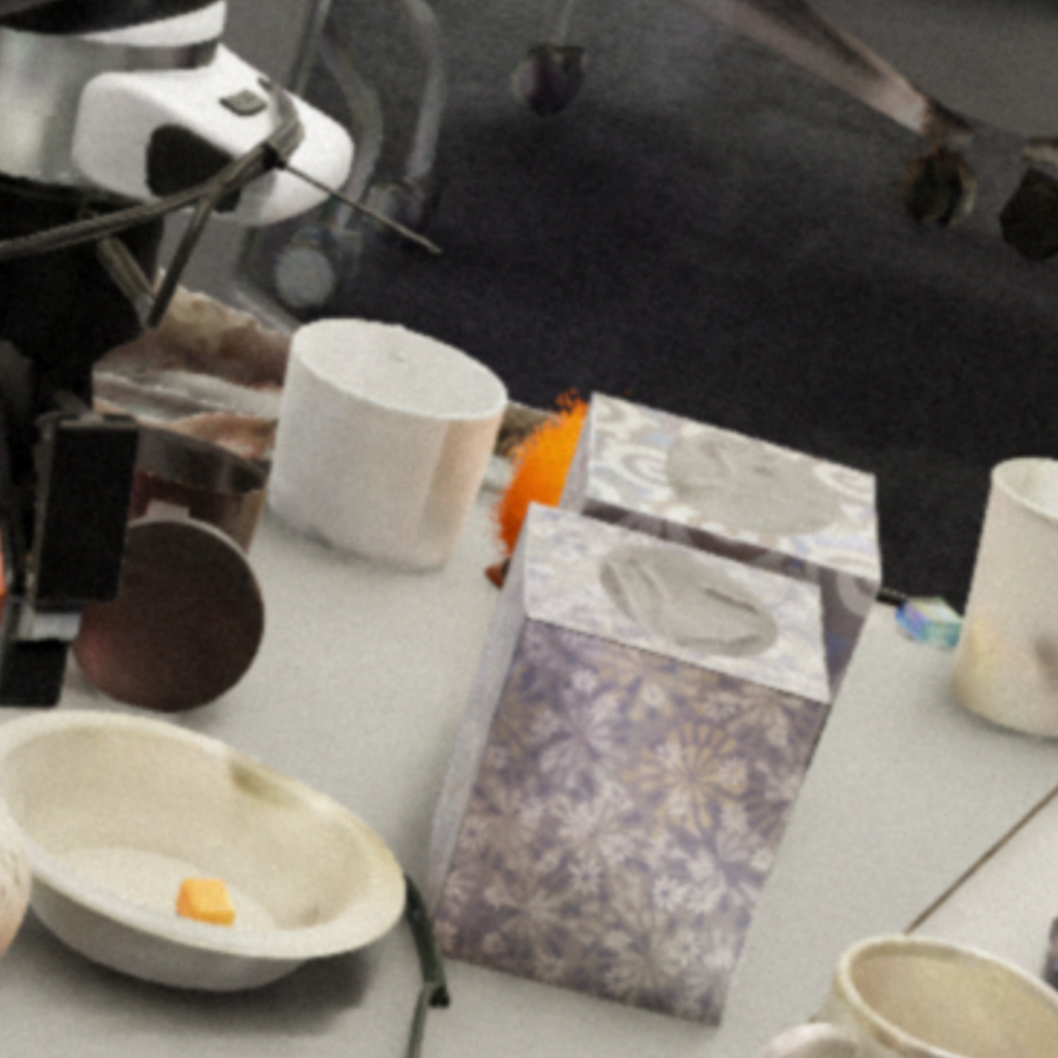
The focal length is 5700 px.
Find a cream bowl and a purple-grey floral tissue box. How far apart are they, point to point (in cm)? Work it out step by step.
Cream bowl: at (308, 891), depth ≈ 195.7 cm
Purple-grey floral tissue box: at (575, 882), depth ≈ 196.0 cm
Difference across the image ≈ 9.2 cm
Depth difference = 196.0 - 195.7 = 0.3 cm
Straight-line distance = sqrt(difference across the image^2 + depth difference^2) = sqrt(9.2^2 + 0.3^2) = 9.2 cm
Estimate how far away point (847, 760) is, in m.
2.23
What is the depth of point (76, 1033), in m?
1.84
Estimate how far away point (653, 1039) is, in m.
1.96
